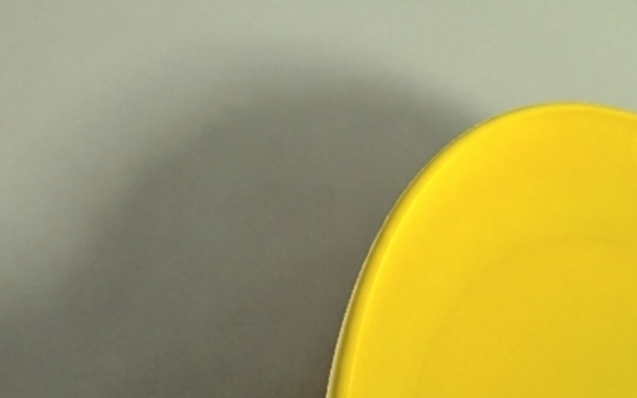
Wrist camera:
the spot at (x=44, y=209) distance from viewpoint	18.2 cm
the spot at (x=334, y=65) distance from viewpoint	24.6 cm
straight-line distance the spot at (x=589, y=275) to the spot at (x=341, y=221)	6.5 cm
the spot at (x=5, y=350) depth estimate	16.4 cm
which farther the spot at (x=341, y=221) vs the spot at (x=589, y=275)	the spot at (x=341, y=221)
